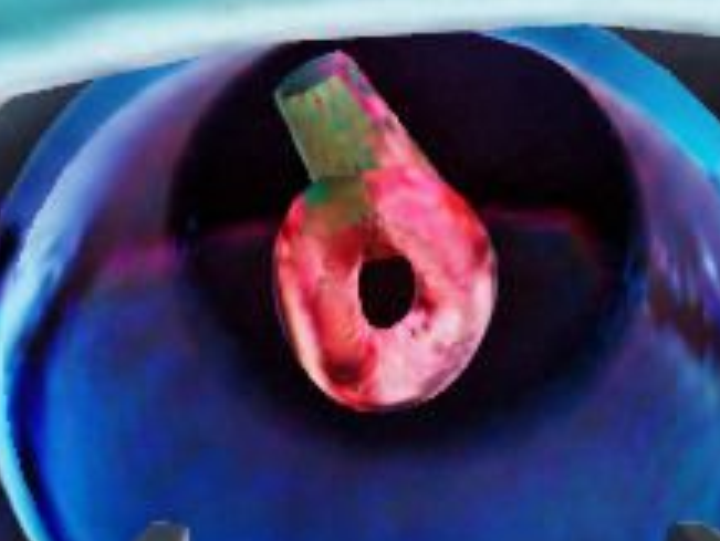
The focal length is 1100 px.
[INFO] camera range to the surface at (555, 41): 3.9 inches
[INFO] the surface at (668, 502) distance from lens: 5.2 inches
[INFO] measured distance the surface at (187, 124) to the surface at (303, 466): 2.1 inches
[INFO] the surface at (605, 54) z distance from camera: 3.9 inches
